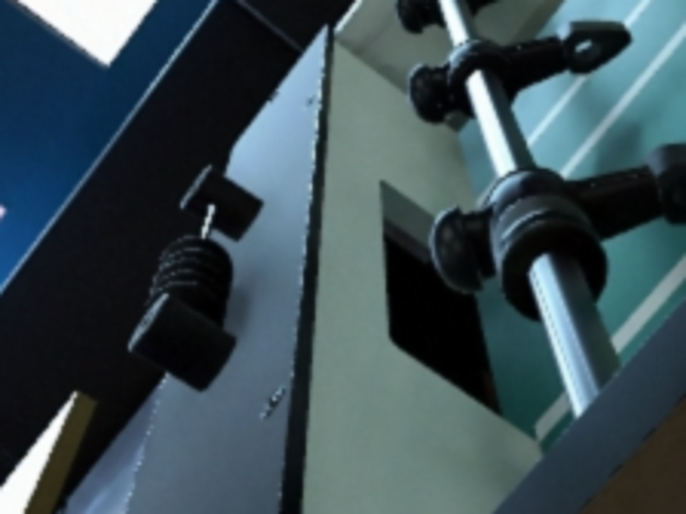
range the foosball rod at (x=516, y=240) to the black score counter at (x=191, y=338) = 168 mm
depth at the spot at (x=580, y=169) = 668 mm
the black score counter at (x=191, y=338) depth from viewpoint = 513 mm
the spot at (x=577, y=310) observed depth = 350 mm
measured depth of the foosball rod at (x=516, y=240) = 390 mm
closest to lens, the spot at (x=332, y=50) or the spot at (x=433, y=399) = the spot at (x=433, y=399)
